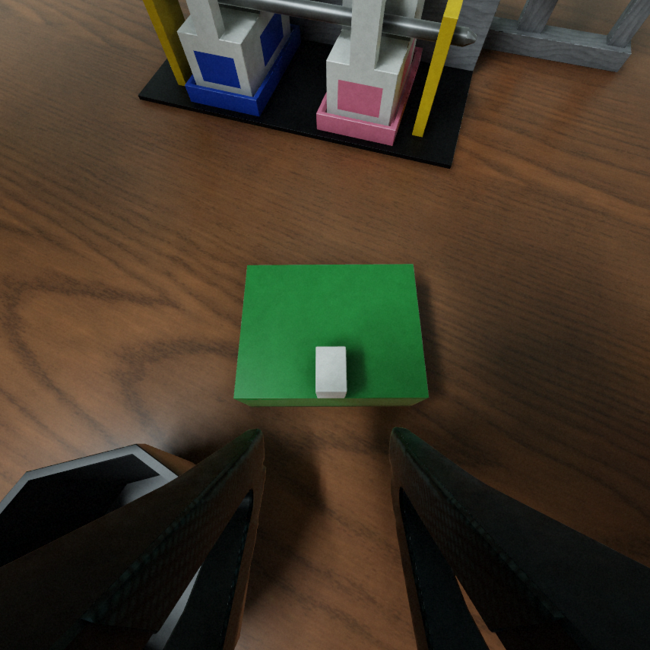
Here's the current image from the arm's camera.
Question: From pixel x=531, y=501, how far is the metal rod at x=305, y=9 in meters? Round it. Reply in plain English.
Answer: That's roughly 0.30 meters.

Question: I want to know how far the metal rod at x=305, y=9 is from the camera. In meters, please. Round it. Reply in plain English.
Answer: Maybe 0.19 meters.

Question: Between pixel x=619, y=264 and pixel x=235, y=140, which is at greater depth? Reply in plain English.
Answer: Pixel x=235, y=140 is more distant.

Question: Guess how far pixel x=467, y=73 is from the lens. In meters, please. Round it. Reply in plain English.
Answer: Depth: 0.26 meters.

Question: distance from camera to pixel x=288, y=141 in meters? Round it. Reply in plain English.
Answer: It's roughly 0.24 meters from the lens.

Question: How far back from the lens is pixel x=531, y=501 in meters? Round it. Reply in plain English.
Answer: 0.16 meters from the camera.

Question: between pixel x=182, y=206 and pixel x=29, y=103 which is further from camera
Reply in plain English.
Answer: Pixel x=29, y=103 is farther.

Question: Tell me the distance between pixel x=467, y=73 and pixel x=235, y=140. In meters, please. Round it. Reply in plain English.
Answer: Looks like 0.20 meters.

